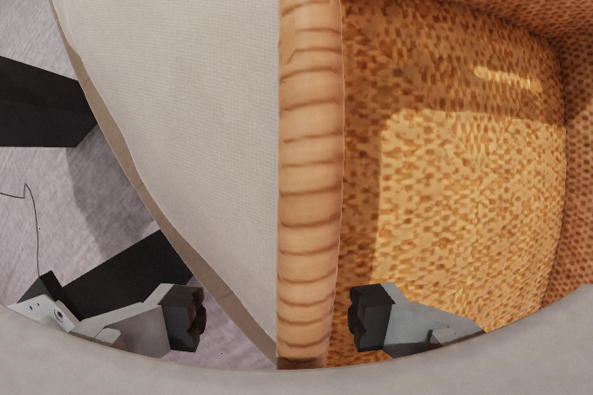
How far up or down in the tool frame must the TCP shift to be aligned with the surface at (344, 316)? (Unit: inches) 2.6 in down.
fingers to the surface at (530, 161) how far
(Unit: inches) 9.2 in.
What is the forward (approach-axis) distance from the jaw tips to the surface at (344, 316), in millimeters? 85 mm.
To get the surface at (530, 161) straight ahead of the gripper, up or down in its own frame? Up.
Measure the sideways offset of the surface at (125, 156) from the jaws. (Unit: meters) 0.252 m left.
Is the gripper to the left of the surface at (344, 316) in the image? Yep.
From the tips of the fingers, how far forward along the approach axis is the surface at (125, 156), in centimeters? 31.4 cm.
